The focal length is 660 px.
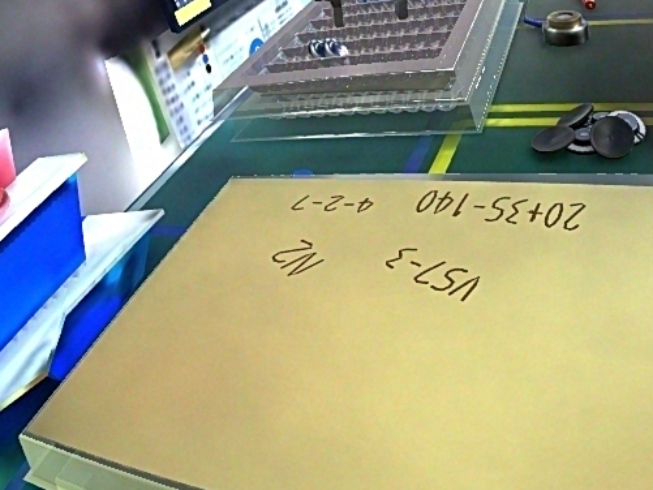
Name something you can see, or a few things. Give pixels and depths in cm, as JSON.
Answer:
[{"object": "metallic cylinder", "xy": [561, 28], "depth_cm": 72.5}, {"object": "tan cardboard cover", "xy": [604, 395], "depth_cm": 24.7}]

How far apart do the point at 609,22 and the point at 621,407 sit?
0.677 meters

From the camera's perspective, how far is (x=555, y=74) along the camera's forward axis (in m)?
0.677

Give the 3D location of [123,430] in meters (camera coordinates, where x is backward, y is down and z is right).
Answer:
(-0.295, 0.090, -0.096)

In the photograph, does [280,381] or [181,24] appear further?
[181,24]

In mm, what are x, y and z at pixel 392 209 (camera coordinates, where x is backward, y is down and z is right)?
(-393, -21, 40)

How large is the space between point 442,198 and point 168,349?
0.596 feet

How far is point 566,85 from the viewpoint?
65.2 centimetres

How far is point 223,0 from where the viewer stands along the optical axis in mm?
760

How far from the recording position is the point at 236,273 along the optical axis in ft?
1.244

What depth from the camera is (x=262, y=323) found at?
33.7cm

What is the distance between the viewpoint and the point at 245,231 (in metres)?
0.414

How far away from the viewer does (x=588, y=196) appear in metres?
0.355

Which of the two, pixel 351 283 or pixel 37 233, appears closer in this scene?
pixel 351 283

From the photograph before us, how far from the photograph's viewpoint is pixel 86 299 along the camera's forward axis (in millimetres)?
460

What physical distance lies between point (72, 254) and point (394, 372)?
288mm

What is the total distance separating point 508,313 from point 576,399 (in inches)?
2.38

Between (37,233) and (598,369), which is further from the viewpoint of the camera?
(37,233)
